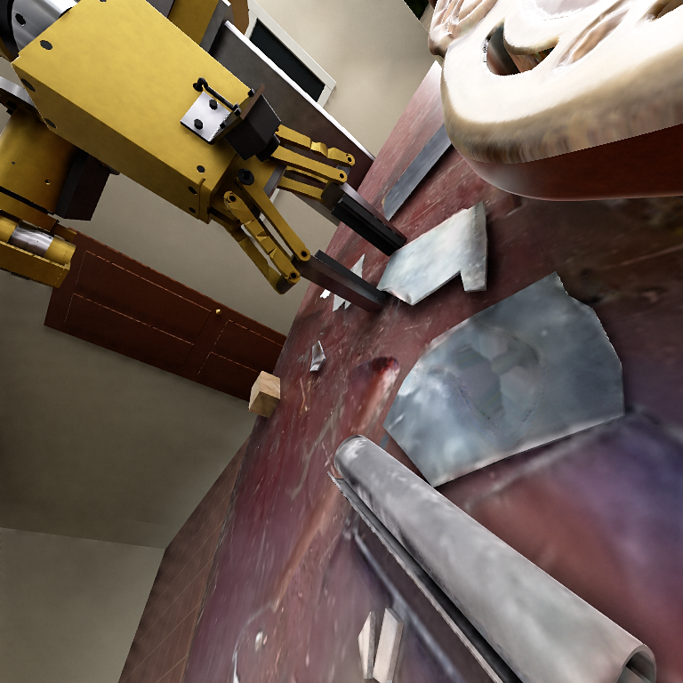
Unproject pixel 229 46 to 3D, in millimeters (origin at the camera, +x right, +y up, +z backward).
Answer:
(-186, 492, -454)

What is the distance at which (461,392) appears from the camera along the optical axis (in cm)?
12.5

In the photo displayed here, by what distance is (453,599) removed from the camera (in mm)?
74

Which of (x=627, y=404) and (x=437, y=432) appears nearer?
(x=627, y=404)

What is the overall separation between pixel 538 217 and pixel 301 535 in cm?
23.4

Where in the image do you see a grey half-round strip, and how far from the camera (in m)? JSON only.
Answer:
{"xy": [542, 644], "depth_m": 0.055}

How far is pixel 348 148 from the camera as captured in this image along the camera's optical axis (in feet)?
1.800

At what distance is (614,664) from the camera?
48mm

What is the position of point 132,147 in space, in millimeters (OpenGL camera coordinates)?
(-114, 106, -148)

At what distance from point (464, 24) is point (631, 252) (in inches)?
6.29

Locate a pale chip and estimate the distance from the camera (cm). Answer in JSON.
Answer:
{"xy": [394, 622], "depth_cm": 10.2}

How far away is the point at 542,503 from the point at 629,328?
6.2cm

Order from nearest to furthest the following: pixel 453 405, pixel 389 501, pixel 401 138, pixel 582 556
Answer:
pixel 582 556, pixel 389 501, pixel 453 405, pixel 401 138

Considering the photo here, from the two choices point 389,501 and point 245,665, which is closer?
point 389,501

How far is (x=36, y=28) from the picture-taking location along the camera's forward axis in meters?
0.134

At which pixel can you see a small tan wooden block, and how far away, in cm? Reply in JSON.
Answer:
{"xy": [267, 385], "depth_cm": 35.4}

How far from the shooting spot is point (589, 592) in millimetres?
69

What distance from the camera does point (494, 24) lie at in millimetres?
131

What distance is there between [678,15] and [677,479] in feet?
0.310

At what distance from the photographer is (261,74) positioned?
18.72 inches
